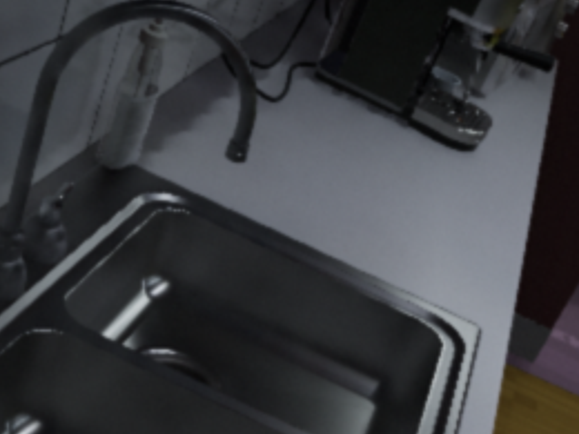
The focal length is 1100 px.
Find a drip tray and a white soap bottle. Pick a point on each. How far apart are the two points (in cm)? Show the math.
Drip tray: pixel (466, 119), depth ~ 208.8 cm
White soap bottle: pixel (136, 79), depth ~ 139.4 cm
Offset in the image plane ~ 54.4 cm
Depth offset = 208.8 - 139.4 = 69.4 cm
Total distance = sqrt(offset in the image plane**2 + depth offset**2) = sqrt(54.4**2 + 69.4**2) = 88.2 cm
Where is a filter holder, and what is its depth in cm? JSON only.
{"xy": [491, 43], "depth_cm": 199.4}
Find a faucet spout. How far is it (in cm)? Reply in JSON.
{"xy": [199, 21], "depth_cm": 101.8}
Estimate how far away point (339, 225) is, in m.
1.585
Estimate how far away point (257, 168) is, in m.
1.647
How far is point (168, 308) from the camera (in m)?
1.476
